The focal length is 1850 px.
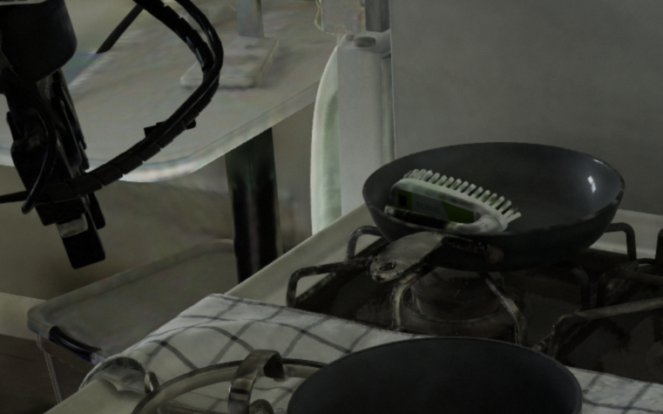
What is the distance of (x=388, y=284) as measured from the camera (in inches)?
61.42

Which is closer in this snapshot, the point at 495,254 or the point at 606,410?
the point at 606,410

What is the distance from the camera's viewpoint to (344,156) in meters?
1.78

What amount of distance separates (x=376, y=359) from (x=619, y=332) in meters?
0.39

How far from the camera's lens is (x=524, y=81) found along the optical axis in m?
1.65

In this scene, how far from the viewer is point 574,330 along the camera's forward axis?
1408mm

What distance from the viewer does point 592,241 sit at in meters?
1.43

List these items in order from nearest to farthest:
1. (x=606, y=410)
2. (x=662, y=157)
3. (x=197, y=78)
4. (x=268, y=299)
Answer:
(x=606, y=410), (x=268, y=299), (x=662, y=157), (x=197, y=78)

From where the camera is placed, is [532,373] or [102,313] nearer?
[532,373]

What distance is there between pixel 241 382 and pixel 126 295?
1968 mm

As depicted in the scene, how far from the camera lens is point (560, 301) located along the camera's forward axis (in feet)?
4.99

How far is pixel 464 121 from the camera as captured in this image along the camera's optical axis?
1.70 m

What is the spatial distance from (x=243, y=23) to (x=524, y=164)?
127.1 cm

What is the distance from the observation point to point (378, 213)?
4.708 ft

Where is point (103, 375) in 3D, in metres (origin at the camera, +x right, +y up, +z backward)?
(-0.166, -0.123, -1.347)

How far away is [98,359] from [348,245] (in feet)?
4.59

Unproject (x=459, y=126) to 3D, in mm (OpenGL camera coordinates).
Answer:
(118, 74, -1705)

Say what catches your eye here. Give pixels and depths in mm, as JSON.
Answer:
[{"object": "dark saucepan", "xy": [345, 403], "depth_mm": 1107}, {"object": "grate", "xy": [574, 318], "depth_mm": 1347}]
